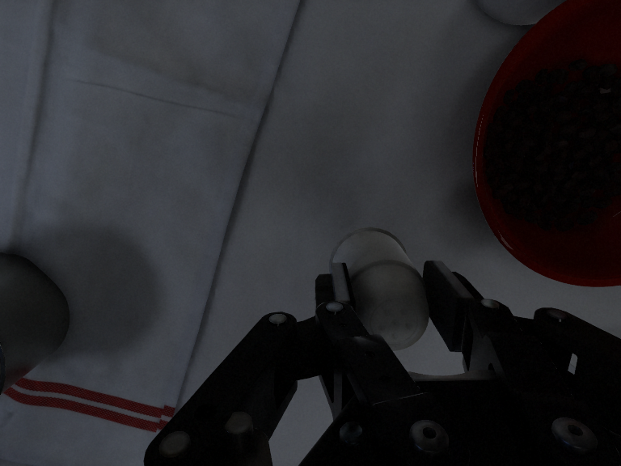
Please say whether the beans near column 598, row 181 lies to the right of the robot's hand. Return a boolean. True
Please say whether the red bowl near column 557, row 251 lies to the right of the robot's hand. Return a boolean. True
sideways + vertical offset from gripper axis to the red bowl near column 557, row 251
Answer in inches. 5.0 in to the right; 0.6 in down
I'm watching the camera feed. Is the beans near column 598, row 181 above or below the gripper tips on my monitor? Above
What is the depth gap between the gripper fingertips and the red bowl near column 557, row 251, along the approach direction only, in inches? 2.7 in
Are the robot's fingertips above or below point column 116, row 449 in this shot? Above
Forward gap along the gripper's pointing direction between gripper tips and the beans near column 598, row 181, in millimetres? 95 mm
